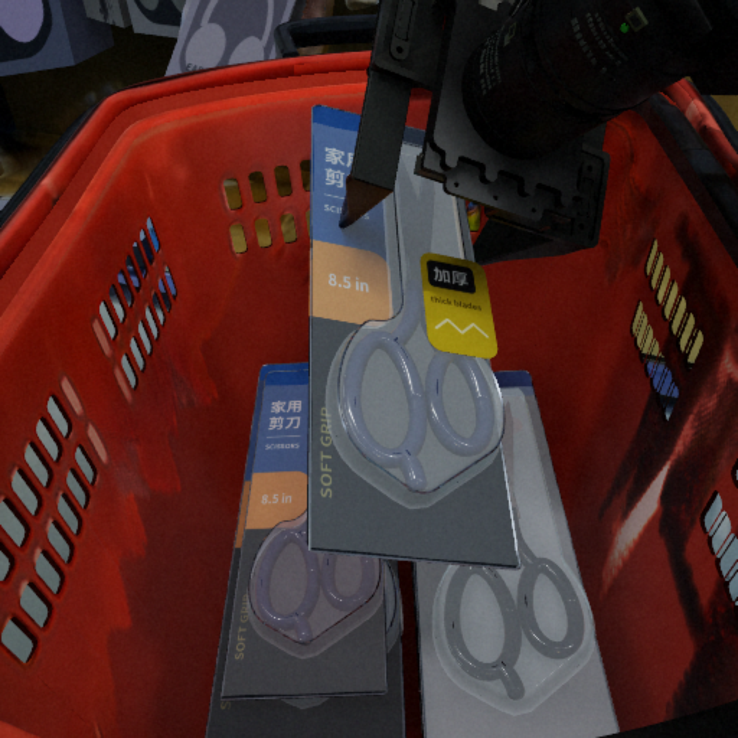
**Which is nearer to us in this shot, the spot at 286,338 or the spot at 56,669?**
spot at 56,669

**Camera-to-spot at 708,152 range in m? Number only.**
0.395

**How much distance lies between the spot at 219,440 and the spot at 708,152, point to point in m? Number only.**
0.386

**Distance of the spot at 286,338 relative to the spot at 30,675 in m? Number only.**
0.347

**Would you say the spot at 681,470 lies more than 0.2 m from where the camera is? True or false?**
true

